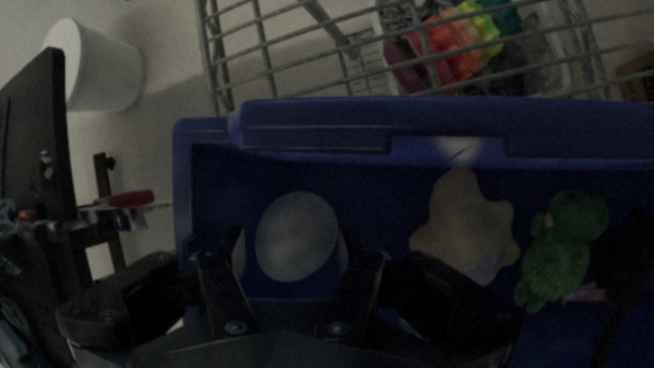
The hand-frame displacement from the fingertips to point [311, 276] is 1.3 cm right, 3.7 cm down and 3.0 cm forward.
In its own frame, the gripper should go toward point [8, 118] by 34.7 cm left and 7.0 cm up.
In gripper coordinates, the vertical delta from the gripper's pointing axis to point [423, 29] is 12.1 cm up.
